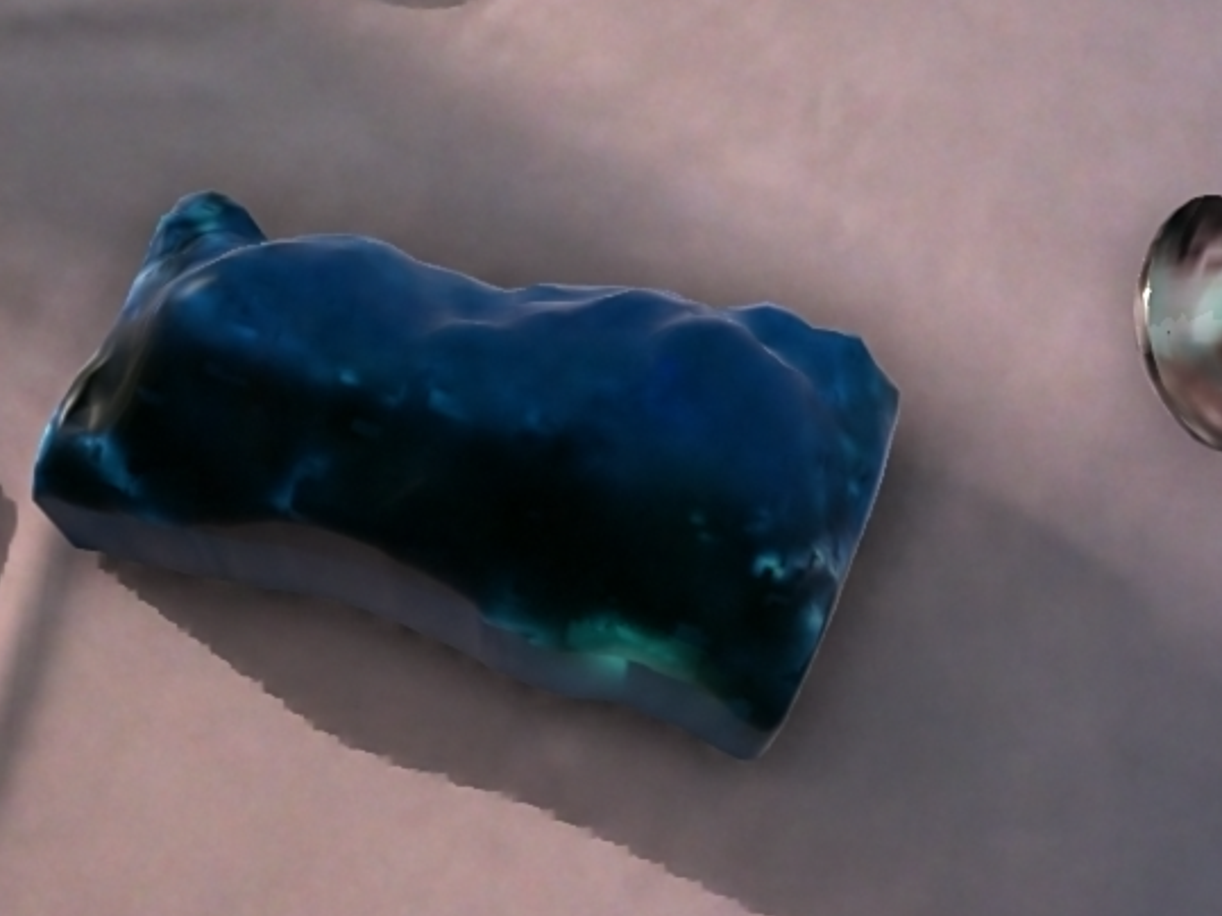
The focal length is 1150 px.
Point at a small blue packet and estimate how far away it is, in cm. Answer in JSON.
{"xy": [608, 520], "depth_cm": 13.6}
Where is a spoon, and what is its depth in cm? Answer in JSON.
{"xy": [1209, 354], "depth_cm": 15.6}
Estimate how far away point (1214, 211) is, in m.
0.149
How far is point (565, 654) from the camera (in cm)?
14.3
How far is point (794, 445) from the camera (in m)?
0.138
